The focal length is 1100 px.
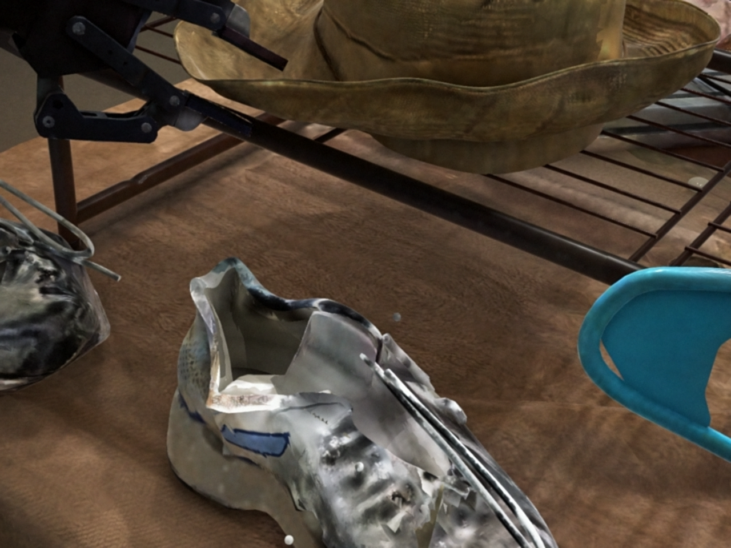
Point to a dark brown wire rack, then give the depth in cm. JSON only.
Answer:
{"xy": [465, 208], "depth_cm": 53.3}

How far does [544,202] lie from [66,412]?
1.320ft

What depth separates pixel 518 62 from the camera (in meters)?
0.54

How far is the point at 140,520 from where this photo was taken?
54.6cm

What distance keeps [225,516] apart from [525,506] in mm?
155

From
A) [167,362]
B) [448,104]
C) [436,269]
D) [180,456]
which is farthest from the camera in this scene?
[436,269]

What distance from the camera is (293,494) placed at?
48.0 centimetres

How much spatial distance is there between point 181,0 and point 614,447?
0.32 m

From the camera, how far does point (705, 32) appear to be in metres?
0.63

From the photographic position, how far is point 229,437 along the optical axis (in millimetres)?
509

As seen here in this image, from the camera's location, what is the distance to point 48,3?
1.706 ft

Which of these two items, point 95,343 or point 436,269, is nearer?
point 95,343

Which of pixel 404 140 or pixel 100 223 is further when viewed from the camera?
pixel 100 223

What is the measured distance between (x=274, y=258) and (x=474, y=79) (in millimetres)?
255

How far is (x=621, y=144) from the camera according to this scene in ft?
3.01

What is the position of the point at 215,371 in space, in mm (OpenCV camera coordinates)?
(-68, 44, 496)

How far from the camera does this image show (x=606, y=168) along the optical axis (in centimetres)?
89.1

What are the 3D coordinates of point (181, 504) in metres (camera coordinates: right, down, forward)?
(-0.093, 0.117, 0.556)
